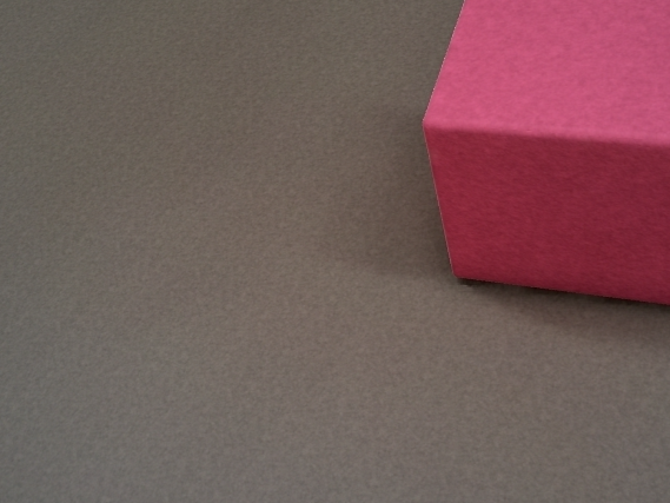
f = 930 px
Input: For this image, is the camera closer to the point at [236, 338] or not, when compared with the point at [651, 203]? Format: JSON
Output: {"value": false}
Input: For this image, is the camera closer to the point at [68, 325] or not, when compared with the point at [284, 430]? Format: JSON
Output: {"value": false}
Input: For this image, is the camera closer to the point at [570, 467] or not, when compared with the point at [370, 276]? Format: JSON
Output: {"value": true}
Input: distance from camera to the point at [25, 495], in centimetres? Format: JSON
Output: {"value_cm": 24.8}
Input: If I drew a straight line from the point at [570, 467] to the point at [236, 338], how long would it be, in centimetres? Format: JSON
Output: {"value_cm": 9.8}
